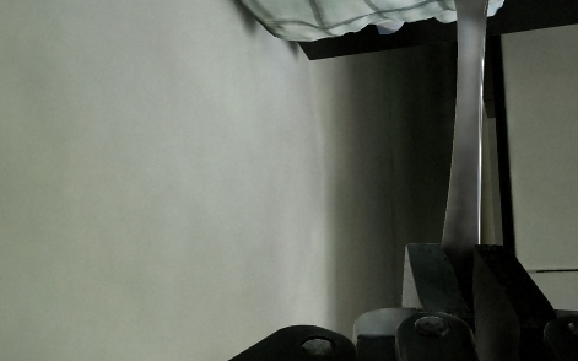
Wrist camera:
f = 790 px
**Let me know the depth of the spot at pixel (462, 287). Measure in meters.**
0.163 meters.

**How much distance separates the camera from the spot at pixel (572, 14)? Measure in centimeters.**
50.2 centimeters.

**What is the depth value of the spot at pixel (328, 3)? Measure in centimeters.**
44.1 centimeters.

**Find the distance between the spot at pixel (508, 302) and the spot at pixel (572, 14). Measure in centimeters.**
40.9 centimeters.

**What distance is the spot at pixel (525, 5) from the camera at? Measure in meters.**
0.493 meters.

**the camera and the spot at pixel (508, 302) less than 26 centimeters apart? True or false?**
True.

